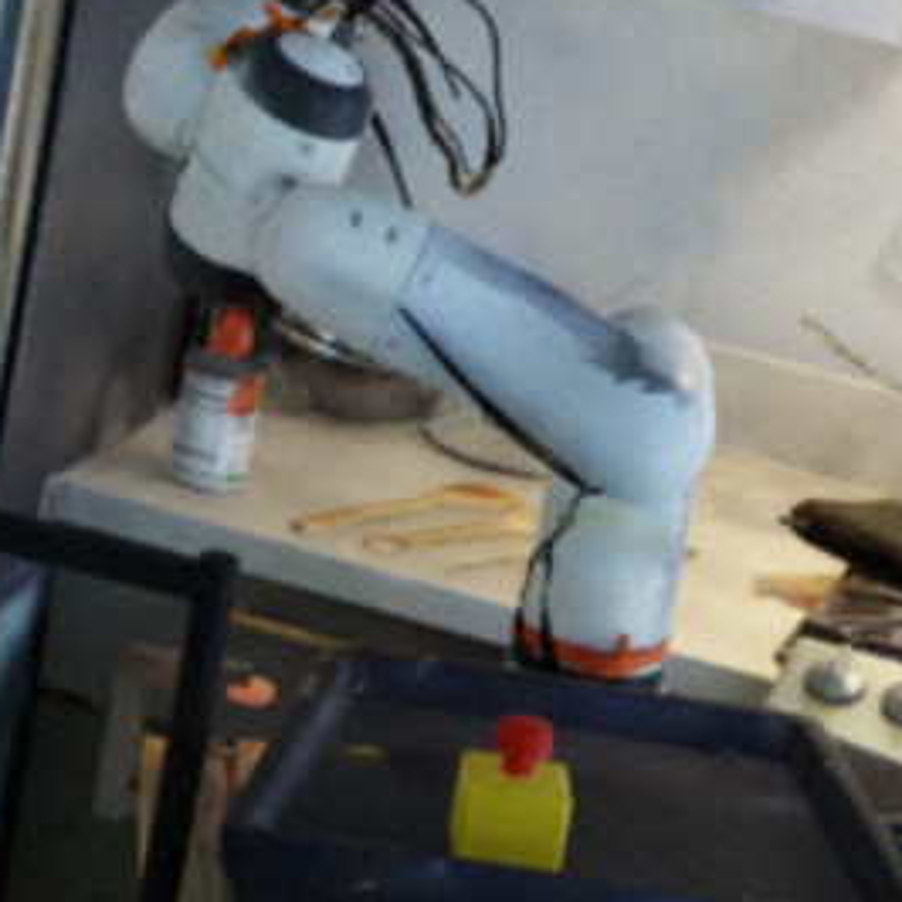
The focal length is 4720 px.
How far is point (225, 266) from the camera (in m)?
3.46
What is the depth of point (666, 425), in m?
3.33
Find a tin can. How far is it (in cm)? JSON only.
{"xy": [215, 452], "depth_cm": 423.4}
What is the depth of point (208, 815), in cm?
343.5
